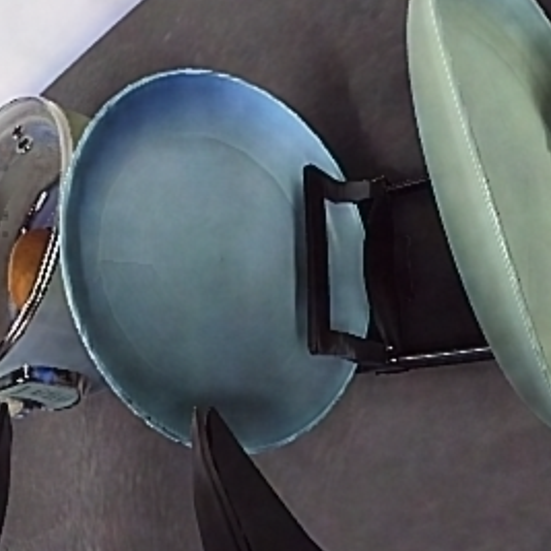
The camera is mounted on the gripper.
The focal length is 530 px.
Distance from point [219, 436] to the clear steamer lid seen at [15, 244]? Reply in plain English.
I get 26.4cm.
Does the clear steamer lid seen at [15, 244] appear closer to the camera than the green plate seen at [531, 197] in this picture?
no
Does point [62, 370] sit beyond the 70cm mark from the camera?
no
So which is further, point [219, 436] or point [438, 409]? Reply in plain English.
point [438, 409]
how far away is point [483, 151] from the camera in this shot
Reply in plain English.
Approximately 17.5cm.
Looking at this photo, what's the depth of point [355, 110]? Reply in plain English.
Point [355, 110] sits about 36.5cm away.
